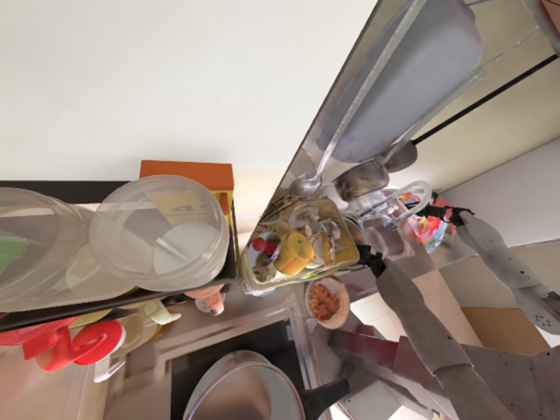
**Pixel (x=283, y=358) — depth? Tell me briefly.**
55.7 centimeters from the camera.

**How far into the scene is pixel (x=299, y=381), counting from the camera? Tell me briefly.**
Looks like 54.3 centimeters.

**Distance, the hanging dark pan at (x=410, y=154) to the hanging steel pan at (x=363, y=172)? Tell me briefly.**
I get 16.9 centimeters.

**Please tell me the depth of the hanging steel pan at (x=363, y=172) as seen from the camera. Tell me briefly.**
45.1 centimeters or so.

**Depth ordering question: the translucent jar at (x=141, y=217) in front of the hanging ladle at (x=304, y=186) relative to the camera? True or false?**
True

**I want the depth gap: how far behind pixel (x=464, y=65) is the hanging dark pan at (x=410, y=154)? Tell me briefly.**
My estimate is 21.2 centimeters.

